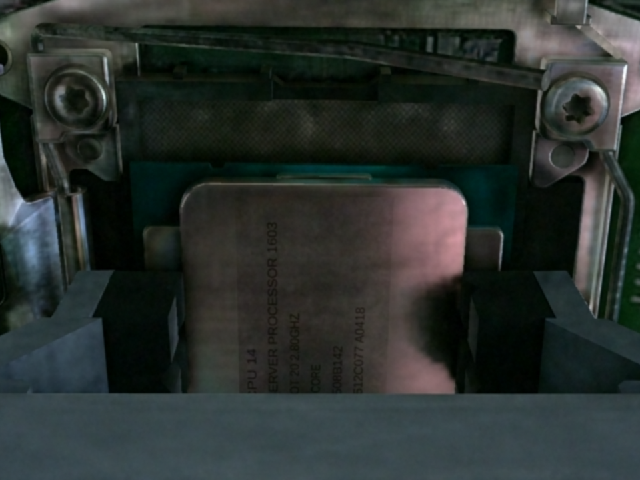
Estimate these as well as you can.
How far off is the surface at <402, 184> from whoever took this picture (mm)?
128 mm
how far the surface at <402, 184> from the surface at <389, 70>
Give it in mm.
19 mm
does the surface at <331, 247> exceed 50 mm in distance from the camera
yes
